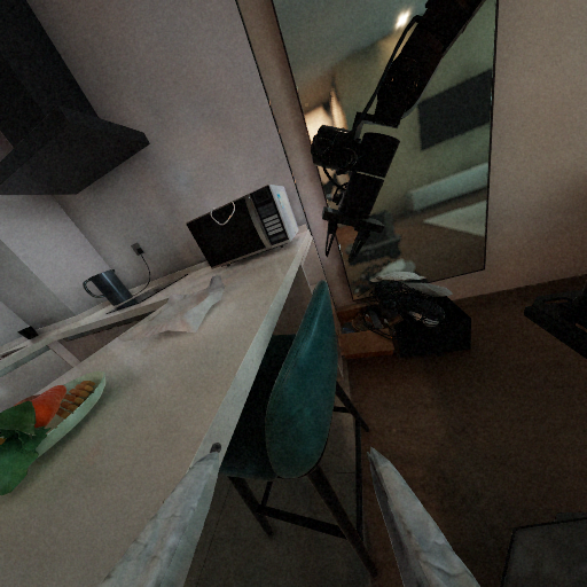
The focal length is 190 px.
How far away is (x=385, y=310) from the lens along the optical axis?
117.0 centimetres

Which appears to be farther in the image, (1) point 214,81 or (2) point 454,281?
(2) point 454,281

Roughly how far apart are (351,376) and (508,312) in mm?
1051

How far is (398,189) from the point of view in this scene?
3.580ft

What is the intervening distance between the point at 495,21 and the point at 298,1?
824 millimetres

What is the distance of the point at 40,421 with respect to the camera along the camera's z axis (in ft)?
0.85

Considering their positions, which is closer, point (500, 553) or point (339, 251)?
point (500, 553)

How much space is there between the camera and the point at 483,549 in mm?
543

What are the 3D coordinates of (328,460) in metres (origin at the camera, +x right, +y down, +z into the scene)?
(0.156, 0.744, 0.848)

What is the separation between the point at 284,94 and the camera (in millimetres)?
990

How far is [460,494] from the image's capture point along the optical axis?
64.1 centimetres

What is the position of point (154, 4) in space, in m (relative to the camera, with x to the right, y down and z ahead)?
(-0.652, -1.356, 0.890)

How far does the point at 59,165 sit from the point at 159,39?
836 mm

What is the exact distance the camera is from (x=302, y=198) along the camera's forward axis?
3.956 feet

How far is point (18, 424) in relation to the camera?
22.4 centimetres

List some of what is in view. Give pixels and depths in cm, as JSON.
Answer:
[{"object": "white crumpled sheet", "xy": [187, 306], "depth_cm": 63.3}, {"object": "microwave oven", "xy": [253, 214], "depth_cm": 87.8}, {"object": "dark container", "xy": [120, 294], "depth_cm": 142.5}, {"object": "black crate", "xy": [425, 333], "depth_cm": 106.0}, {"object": "teal bar stool", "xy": [294, 390], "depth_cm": 28.4}, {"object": "orange carrot", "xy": [22, 431], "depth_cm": 22.9}]

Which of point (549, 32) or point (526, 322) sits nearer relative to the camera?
point (549, 32)

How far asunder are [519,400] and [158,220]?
2.25 meters
